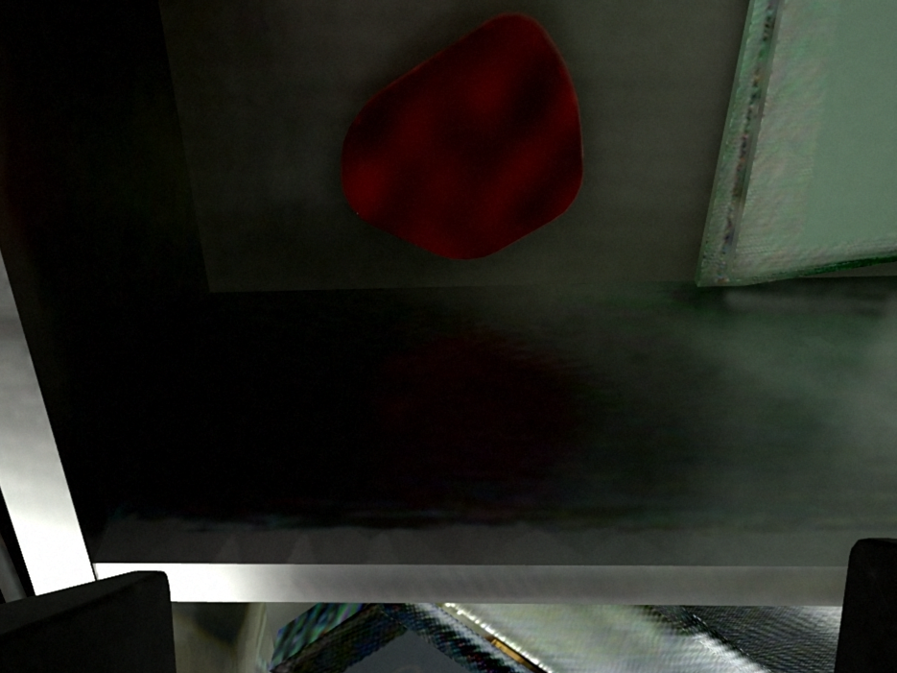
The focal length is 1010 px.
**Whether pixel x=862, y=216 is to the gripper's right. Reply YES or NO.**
YES.

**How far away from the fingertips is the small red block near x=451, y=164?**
4.2 in.

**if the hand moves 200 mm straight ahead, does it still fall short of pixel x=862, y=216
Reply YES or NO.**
NO.

